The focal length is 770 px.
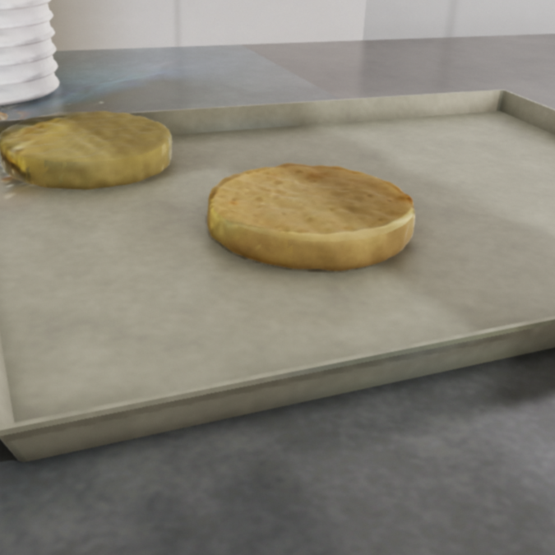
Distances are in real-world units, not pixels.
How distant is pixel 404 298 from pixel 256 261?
0.057 m

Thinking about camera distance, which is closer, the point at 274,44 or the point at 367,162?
the point at 367,162

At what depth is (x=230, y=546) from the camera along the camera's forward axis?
0.166 meters

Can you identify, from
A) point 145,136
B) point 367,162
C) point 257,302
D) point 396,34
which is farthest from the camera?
point 396,34

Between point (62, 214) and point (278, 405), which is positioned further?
point (62, 214)

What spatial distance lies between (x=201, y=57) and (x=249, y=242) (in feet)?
1.211

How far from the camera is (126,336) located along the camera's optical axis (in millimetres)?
234

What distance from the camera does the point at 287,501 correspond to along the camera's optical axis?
179mm

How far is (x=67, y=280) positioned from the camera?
0.868ft

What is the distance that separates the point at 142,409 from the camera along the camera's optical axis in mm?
189

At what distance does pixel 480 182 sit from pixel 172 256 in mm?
166

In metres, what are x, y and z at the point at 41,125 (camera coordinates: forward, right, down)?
(0.377, -0.115, -0.074)

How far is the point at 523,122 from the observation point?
1.539 feet

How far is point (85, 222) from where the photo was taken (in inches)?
12.16

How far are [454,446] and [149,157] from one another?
20.9cm

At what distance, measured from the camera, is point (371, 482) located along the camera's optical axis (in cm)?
18.6

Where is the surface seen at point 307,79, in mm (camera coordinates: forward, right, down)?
(559, 22, -144)
